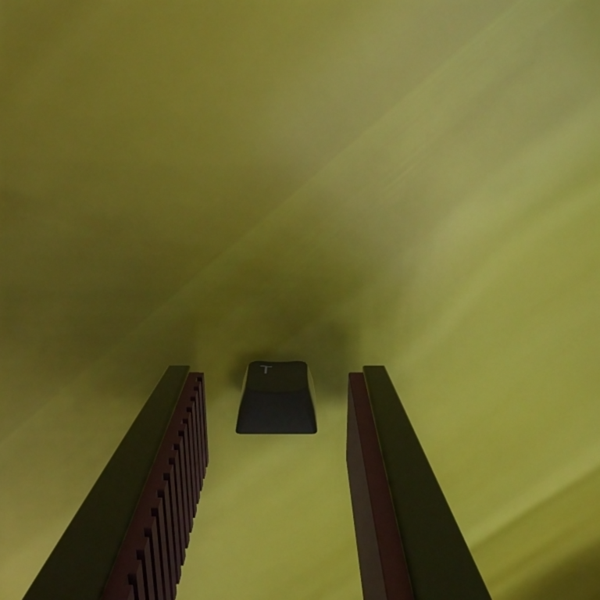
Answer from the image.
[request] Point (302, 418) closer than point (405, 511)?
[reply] No.
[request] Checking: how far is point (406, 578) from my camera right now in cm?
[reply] Approximately 7.4cm.
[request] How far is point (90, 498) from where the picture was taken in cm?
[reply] Approximately 8.7cm.
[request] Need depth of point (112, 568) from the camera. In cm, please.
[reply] Approximately 7.5cm.
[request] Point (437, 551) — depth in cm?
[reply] Approximately 7.7cm.
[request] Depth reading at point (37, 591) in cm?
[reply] Approximately 7.1cm.
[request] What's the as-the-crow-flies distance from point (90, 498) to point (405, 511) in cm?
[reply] Approximately 4.4cm.
